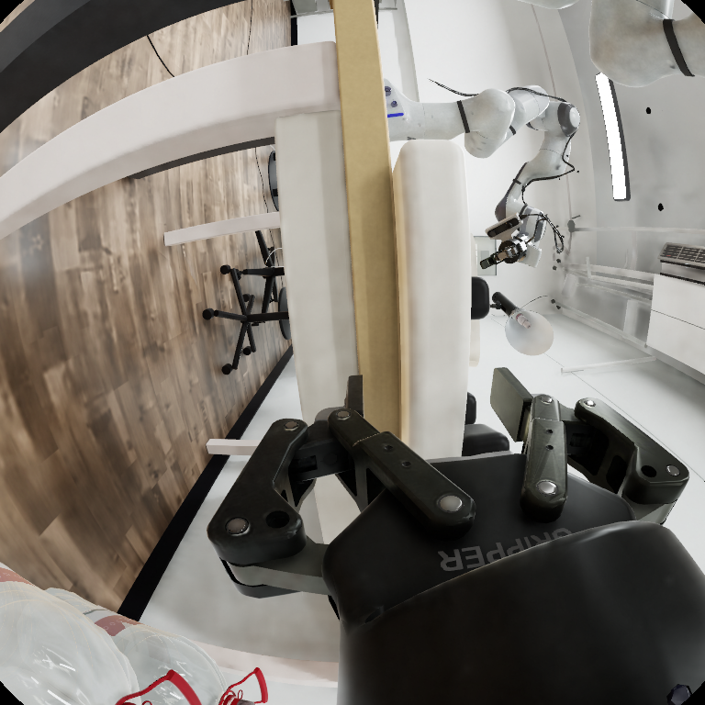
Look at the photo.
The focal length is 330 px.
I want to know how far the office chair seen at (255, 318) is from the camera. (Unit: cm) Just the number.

164.8

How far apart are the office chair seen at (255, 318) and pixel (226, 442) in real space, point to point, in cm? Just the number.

65.0

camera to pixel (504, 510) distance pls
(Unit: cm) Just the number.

7.0

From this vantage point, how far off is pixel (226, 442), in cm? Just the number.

134.2

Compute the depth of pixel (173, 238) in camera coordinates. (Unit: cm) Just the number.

105.6

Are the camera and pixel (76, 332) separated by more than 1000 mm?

No

